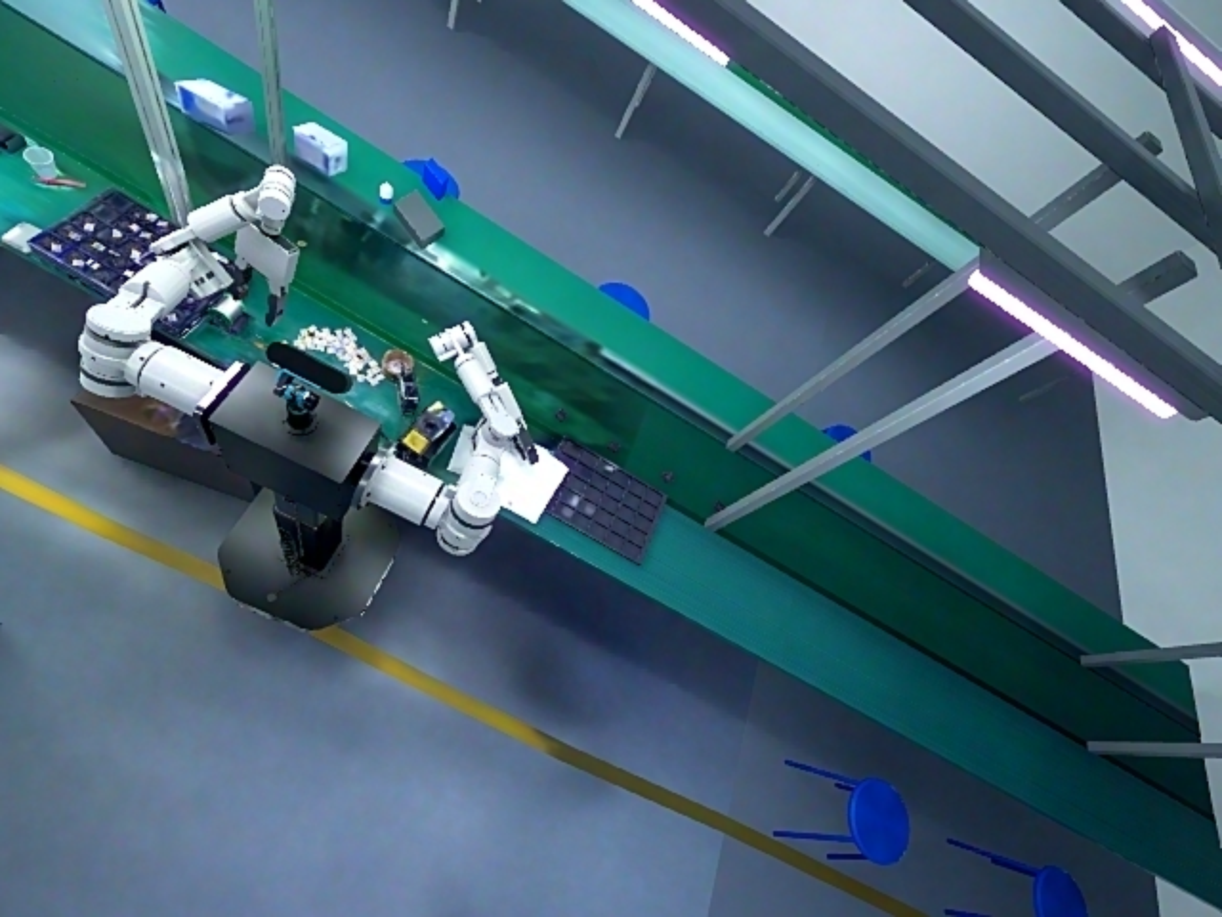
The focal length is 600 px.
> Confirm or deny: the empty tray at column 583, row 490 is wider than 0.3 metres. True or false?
True.
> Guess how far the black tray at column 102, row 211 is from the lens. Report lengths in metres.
1.79 metres.
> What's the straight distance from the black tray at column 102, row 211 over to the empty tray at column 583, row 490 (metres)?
1.69 metres.
